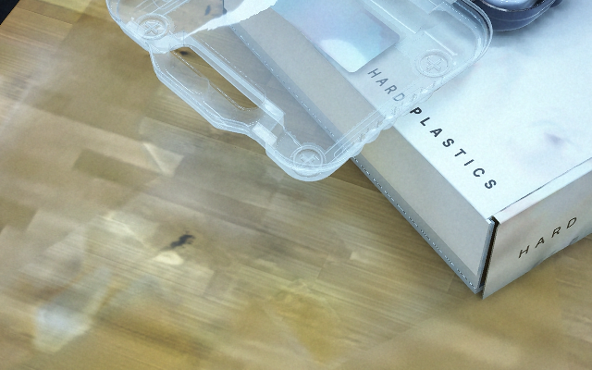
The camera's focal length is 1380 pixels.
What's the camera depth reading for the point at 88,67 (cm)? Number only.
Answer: 136
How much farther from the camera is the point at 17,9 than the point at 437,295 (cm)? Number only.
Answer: 21
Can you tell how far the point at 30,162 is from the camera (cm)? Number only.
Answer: 128
